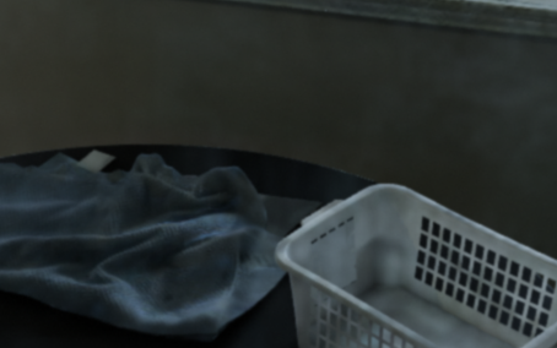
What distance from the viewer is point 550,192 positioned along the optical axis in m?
1.878

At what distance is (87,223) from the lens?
1.477 meters

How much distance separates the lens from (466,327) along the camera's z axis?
1.345 meters

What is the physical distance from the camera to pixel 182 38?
6.320 feet

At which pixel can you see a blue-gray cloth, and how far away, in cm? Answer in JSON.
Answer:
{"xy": [198, 235], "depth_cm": 145.1}

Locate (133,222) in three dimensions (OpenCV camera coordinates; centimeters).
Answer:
(-17.0, 5.7, 147.5)

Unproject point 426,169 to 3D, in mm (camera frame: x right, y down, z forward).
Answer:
(223, -6, 1920)

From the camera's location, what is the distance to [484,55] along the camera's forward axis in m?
1.795

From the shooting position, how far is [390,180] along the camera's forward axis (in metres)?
1.949

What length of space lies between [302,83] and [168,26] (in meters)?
0.222

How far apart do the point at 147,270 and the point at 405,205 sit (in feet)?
0.980

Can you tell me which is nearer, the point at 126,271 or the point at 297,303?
the point at 297,303

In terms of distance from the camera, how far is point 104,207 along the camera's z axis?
1503 mm

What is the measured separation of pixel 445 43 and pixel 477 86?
0.079 meters

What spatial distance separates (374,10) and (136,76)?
0.414m

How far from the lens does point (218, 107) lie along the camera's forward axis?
1972mm
